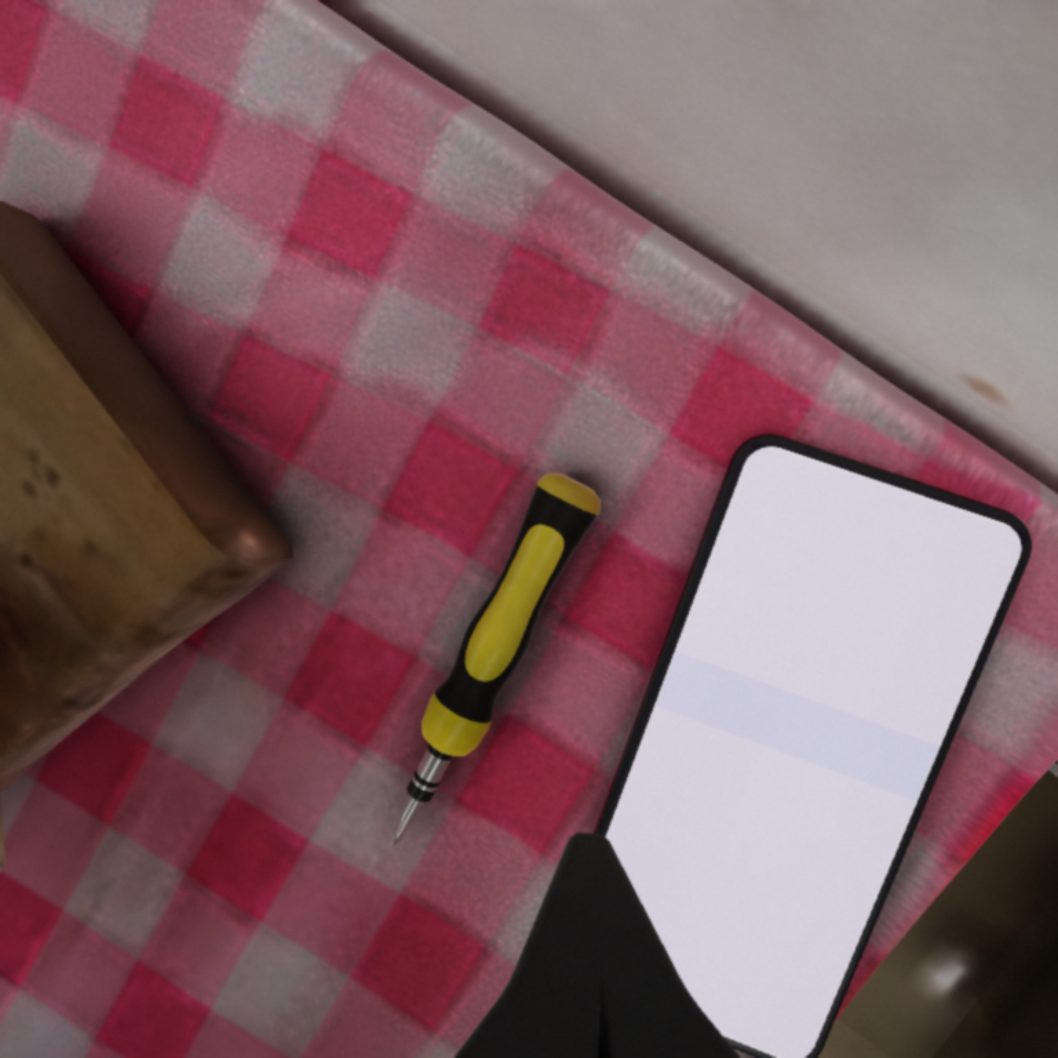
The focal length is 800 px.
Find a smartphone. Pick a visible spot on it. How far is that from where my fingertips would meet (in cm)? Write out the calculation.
Where the fingertips would meet: at (587, 871), depth ≈ 10.3 cm
Smartphone: at (809, 686), depth ≈ 21.1 cm
Forward = object depth - fingertip depth = 21.1 - 10.3 = 10.8 cm
Right of the fingertips ≈ 6.6 cm
Down from the fingertips ≈ -0.3 cm
Total distance = √(forward² + right² + down²) = √(10.8² + 6.6² + (-0.3)²) = 12.7 cm
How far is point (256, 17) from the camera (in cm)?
21.6
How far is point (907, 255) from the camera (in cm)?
15.4
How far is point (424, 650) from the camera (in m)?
0.231
